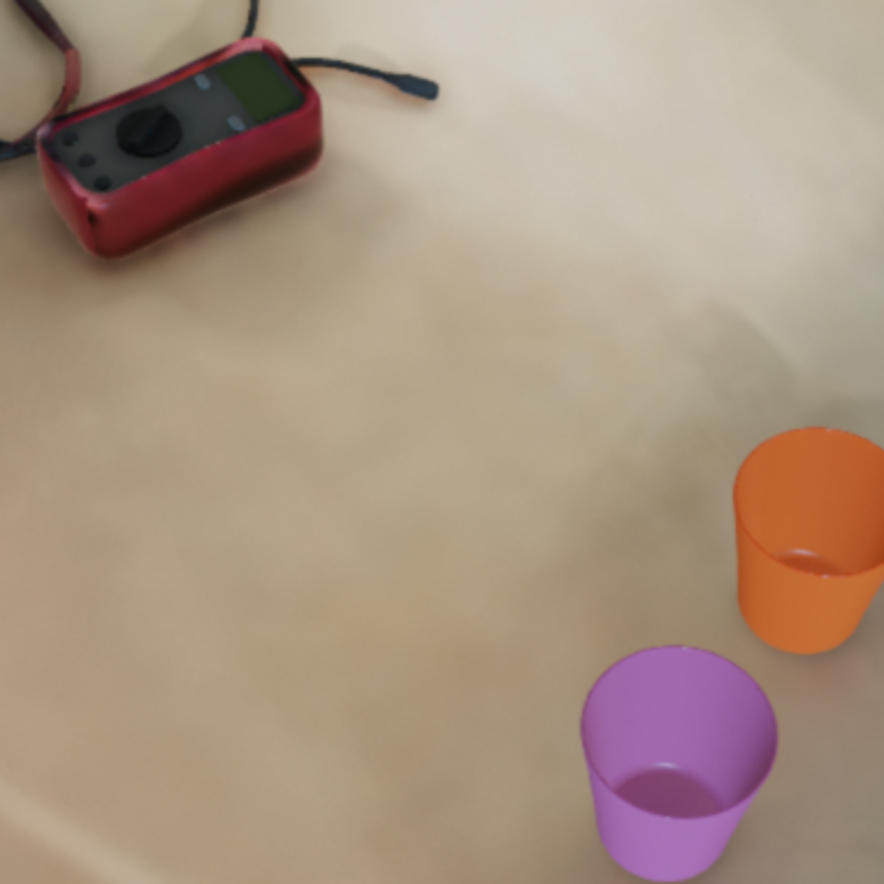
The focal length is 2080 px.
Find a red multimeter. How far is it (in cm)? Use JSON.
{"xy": [267, 142], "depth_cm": 106.0}
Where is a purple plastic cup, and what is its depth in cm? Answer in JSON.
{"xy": [687, 729], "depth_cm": 88.2}
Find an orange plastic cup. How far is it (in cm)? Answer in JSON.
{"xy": [799, 525], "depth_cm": 95.4}
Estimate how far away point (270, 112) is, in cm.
106.7
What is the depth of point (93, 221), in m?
1.036
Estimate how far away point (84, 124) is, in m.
1.062
